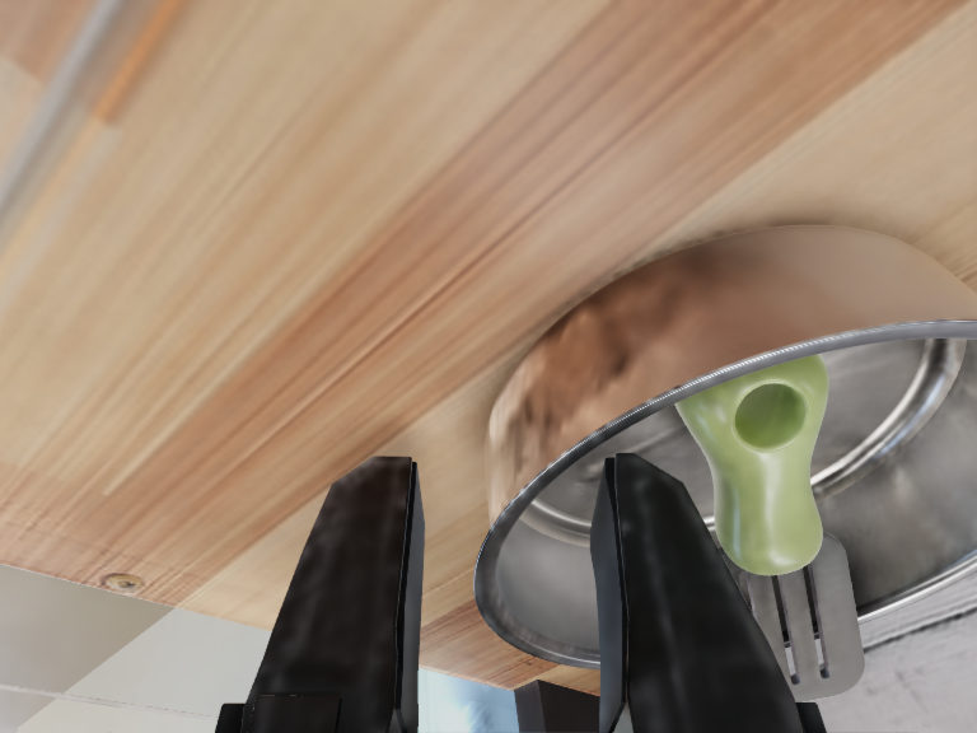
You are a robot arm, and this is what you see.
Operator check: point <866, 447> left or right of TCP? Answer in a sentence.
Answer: To center on point <866, 447>, the arm must translate right.
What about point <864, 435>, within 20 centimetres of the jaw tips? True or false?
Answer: True.
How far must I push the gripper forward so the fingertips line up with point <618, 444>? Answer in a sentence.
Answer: Along the gripper's pointing direction, point <618, 444> lies ahead of the fingertips by 2 centimetres.
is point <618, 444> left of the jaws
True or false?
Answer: False.
